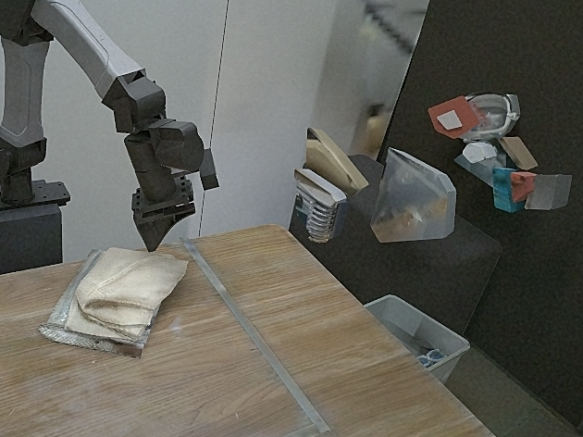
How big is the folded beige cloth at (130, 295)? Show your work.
Actual size: about 13.1 cm
Endpoints: (79, 282), (159, 303)
Apparent size = sqrt((159 - 79)^2 + (303 - 282)^2) = 83 px
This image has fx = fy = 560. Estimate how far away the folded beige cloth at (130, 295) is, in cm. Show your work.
Distance from the camera = focal length * actual size / apparent size = 560 * 13.1 / 83 = 88.4 cm
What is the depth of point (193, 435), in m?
0.713
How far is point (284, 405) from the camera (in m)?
0.770
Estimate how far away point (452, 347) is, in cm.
178.3
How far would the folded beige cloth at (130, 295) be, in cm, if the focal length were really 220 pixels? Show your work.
Distance from the camera = focal length * actual size / apparent size = 220 * 13.1 / 83 = 34.7 cm
